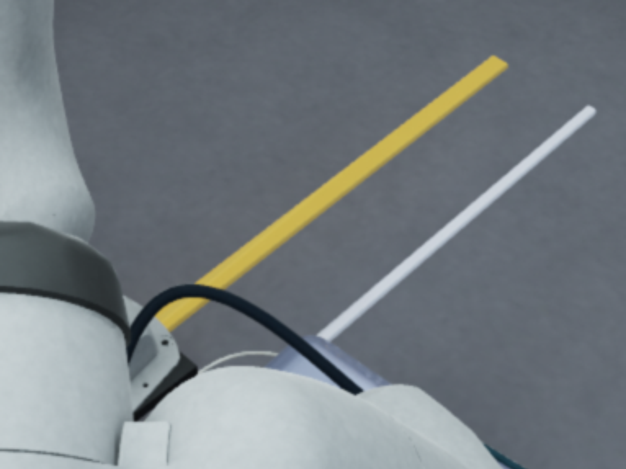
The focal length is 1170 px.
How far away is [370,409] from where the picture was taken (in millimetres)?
507

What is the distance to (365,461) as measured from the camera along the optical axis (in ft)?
1.534

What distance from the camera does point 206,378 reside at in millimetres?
469

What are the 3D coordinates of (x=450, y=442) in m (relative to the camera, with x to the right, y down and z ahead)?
(0.081, 0.123, 0.689)

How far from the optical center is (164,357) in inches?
46.99

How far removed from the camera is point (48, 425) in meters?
0.429

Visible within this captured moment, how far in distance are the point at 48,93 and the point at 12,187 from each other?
0.245ft

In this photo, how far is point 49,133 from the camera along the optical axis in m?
0.850

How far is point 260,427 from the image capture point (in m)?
0.443

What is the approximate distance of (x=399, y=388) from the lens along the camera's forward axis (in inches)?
28.57

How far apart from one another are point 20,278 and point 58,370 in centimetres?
3.9

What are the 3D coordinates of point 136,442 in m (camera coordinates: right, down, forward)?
(-0.068, 0.080, 0.451)

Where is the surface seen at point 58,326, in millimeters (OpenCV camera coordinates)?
(-98, 35, 451)

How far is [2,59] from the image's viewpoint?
31.86 inches
